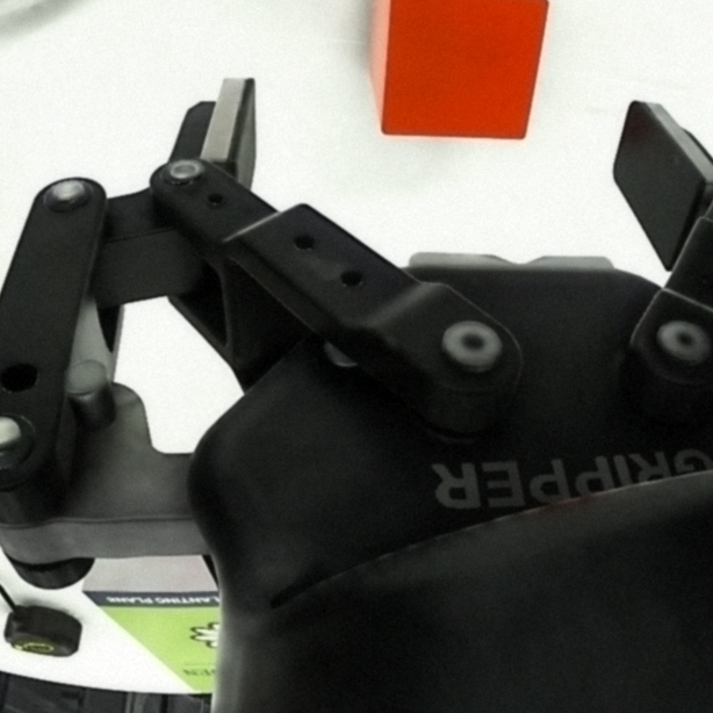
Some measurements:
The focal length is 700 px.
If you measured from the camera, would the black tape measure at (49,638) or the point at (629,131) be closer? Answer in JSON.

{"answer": "point at (629,131)"}

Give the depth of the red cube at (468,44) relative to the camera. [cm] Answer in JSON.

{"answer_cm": 19.3}

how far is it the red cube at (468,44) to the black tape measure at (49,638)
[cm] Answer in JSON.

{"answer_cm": 62.8}

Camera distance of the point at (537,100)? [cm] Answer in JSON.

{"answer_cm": 26.1}

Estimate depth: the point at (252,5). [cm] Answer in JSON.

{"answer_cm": 22.6}

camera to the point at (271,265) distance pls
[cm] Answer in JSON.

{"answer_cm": 8.4}

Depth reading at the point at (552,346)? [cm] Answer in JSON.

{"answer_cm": 8.5}

